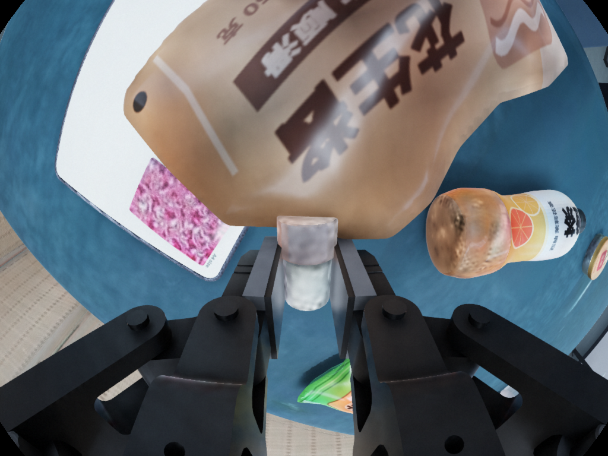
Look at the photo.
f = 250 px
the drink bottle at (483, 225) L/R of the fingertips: right
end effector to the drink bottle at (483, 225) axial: 0.046m
